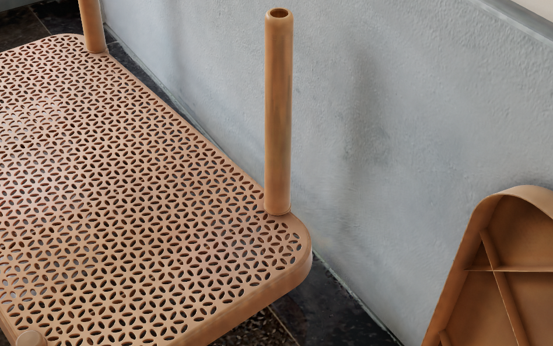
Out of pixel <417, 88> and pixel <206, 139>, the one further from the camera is pixel <206, 139>.
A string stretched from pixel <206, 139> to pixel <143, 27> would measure 17.8 inches.
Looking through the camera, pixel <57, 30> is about 67.0 inches away.
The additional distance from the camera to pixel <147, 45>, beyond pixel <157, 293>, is 23.7 inches.
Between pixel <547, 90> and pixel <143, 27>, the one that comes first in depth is pixel <547, 90>.
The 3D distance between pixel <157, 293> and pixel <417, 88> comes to 17.8 inches.
